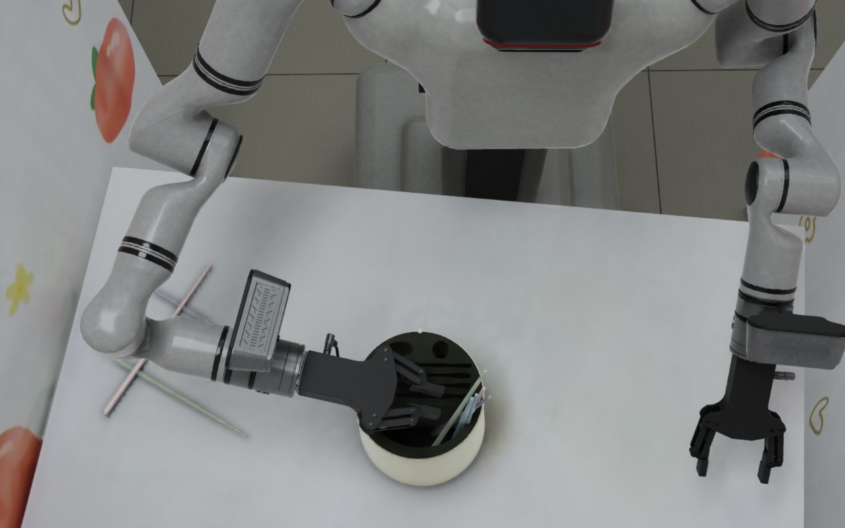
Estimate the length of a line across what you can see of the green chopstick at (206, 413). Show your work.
Physical size ≈ 17.2 cm
Edges: (137, 371), (247, 438)
Size in pixels = √((247 − 137)² + (438 − 371)²) = 129 px
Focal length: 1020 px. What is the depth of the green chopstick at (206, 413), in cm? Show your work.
Distance = focal length × physical size ÷ size in pixels = 1020 × 17.2 ÷ 129 = 136.0 cm
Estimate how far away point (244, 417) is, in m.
1.32
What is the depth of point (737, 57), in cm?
114.5
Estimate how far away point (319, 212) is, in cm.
141.4
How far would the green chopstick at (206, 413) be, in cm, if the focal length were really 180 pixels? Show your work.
Distance = focal length × physical size ÷ size in pixels = 180 × 17.2 ÷ 129 = 24.0 cm
